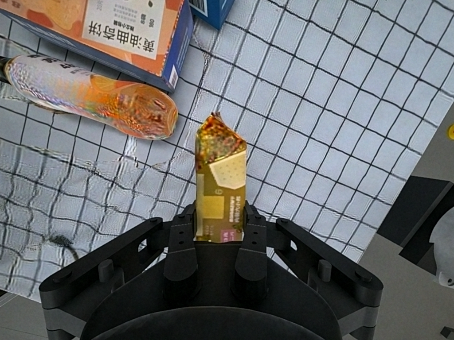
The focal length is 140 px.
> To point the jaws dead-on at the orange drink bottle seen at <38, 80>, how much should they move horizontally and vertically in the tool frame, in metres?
Left by 0.191 m, up by 0.135 m
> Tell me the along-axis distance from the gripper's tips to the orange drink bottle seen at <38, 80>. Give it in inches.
About 0.9 in
